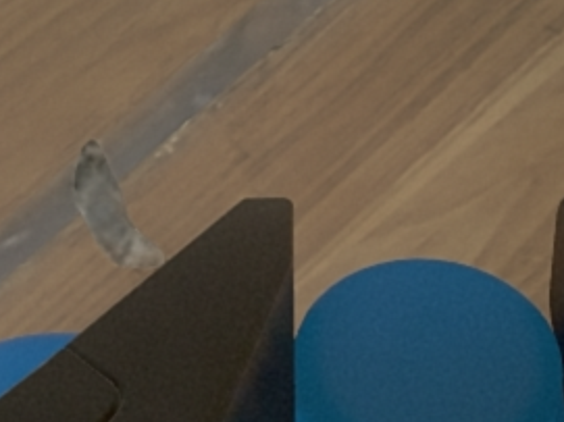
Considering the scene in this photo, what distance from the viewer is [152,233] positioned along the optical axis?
436mm

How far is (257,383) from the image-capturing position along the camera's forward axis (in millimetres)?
81

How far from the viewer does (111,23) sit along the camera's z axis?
1.570ft

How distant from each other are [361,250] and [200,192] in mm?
57

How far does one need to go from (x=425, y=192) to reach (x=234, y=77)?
0.258 ft

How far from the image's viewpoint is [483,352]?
0.350ft

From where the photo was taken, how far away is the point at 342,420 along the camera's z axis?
10.2cm

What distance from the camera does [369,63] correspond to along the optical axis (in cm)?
45.0

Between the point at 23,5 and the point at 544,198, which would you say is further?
the point at 23,5

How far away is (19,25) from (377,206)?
0.15 meters

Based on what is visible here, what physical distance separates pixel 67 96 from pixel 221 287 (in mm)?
389

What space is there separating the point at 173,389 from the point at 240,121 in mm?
380

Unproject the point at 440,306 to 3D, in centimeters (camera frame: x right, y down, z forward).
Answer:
(1.3, 0.8, 11.0)

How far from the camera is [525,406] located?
103 mm

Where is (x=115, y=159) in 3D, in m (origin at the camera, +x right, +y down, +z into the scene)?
(-0.055, -0.017, 0.452)

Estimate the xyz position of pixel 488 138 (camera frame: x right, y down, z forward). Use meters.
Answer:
(0.063, -0.022, 0.428)

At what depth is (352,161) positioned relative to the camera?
434 mm

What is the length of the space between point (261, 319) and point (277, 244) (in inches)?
0.56

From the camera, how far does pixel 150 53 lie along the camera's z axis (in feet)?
1.54
